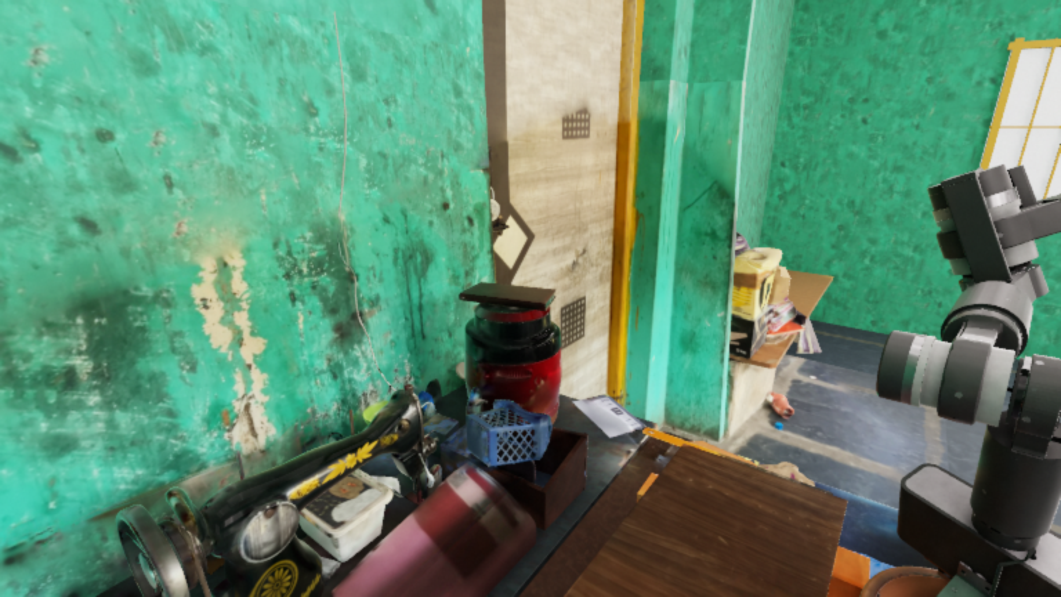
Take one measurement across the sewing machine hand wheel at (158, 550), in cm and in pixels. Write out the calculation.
Actual span ≈ 9.9 cm
Edges: (123, 550), (214, 550)
Span in the image = 214 - 123 = 91 px
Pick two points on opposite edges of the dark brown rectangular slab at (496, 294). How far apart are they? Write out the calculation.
Actual span ≈ 18.3 cm
Edges: (463, 291), (553, 300)
Span in the image = √((553 - 463)² + (300 - 291)²) = 90 px
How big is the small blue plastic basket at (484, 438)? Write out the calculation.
Actual span ≈ 13.5 cm
Edges: (467, 434), (552, 430)
Span in the image = √((552 - 467)² + (434 - 430)²) = 85 px
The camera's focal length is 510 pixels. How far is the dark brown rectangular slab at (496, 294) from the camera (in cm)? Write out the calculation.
Depth = focal length · actual span / span in the image = 510 · 18.3 / 90 = 103.7 cm
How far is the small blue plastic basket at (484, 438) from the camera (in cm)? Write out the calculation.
Depth = focal length · actual span / span in the image = 510 · 13.5 / 85 = 81.0 cm
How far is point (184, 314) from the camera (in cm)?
75.1
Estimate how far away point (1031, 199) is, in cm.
58.5
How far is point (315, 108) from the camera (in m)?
0.861
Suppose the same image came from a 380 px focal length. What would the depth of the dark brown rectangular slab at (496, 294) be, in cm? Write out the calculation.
Depth = focal length · actual span / span in the image = 380 · 18.3 / 90 = 77.3 cm
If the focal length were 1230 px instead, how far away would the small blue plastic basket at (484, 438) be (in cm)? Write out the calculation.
Depth = focal length · actual span / span in the image = 1230 · 13.5 / 85 = 195.4 cm
